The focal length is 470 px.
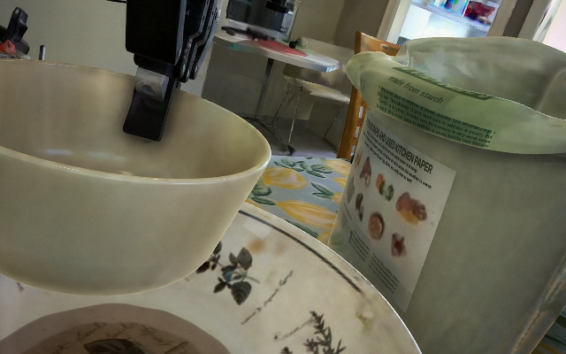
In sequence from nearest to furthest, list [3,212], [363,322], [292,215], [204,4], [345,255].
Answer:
1. [3,212]
2. [204,4]
3. [363,322]
4. [345,255]
5. [292,215]

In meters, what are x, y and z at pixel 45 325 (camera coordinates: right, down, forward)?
(-0.145, 0.090, 0.290)

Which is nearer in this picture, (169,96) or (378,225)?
(169,96)

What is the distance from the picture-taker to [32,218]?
0.159m

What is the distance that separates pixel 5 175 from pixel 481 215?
0.855ft

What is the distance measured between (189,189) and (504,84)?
393 millimetres

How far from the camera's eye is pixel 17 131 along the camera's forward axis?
24.5 cm

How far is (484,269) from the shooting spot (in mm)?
304

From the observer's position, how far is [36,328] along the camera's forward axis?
285 millimetres

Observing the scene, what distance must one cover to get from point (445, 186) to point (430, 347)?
0.116 metres

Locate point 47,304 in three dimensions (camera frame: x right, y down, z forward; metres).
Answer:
(-0.152, 0.082, 0.305)

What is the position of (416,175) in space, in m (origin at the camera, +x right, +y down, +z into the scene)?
(0.094, -0.001, 0.335)

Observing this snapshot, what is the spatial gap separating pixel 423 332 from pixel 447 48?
0.292m

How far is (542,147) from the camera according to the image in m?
0.253

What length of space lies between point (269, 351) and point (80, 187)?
8.13 inches

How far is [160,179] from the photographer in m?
0.159

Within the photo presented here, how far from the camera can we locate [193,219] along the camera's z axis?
0.180m

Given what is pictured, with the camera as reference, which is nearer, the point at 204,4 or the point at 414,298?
the point at 204,4

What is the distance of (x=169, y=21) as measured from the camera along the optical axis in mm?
232

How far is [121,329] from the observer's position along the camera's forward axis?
30.4cm

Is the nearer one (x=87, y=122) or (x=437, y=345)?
(x=87, y=122)

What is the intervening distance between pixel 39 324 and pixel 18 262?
140 mm

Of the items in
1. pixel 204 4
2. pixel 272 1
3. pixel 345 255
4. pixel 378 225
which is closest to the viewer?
pixel 204 4
